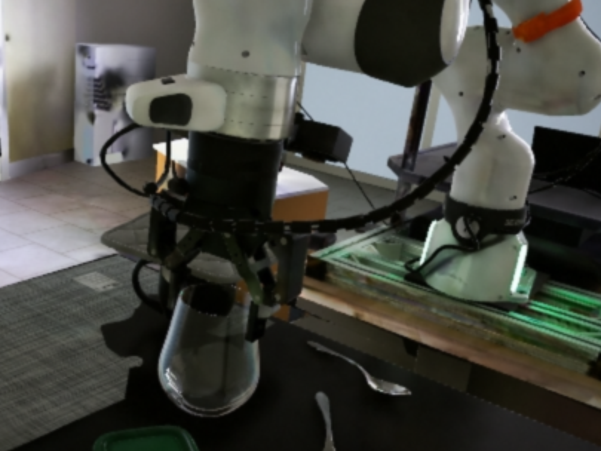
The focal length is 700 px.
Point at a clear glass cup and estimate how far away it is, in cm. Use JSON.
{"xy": [204, 356], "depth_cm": 58.3}
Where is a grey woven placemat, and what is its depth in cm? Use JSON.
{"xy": [3, 347], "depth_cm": 83.3}
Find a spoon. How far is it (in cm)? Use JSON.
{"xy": [388, 389], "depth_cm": 83.0}
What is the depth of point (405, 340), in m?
1.090
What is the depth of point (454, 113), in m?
1.022
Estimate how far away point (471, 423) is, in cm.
78.2
